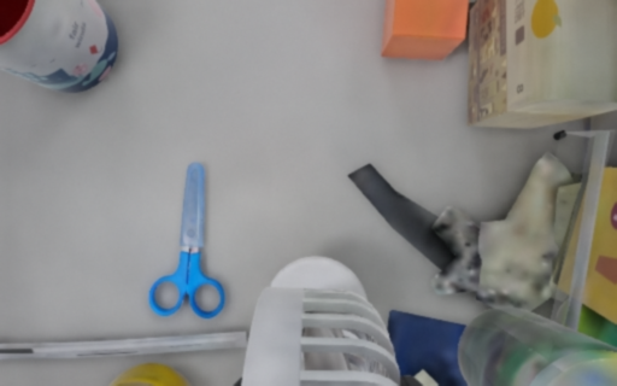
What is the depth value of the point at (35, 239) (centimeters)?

32.9

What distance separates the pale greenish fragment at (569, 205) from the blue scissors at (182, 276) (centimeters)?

29.4

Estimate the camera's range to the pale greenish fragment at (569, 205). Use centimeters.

27.9

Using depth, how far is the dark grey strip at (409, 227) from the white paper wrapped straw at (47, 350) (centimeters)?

30.6

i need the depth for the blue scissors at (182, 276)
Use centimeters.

32.0

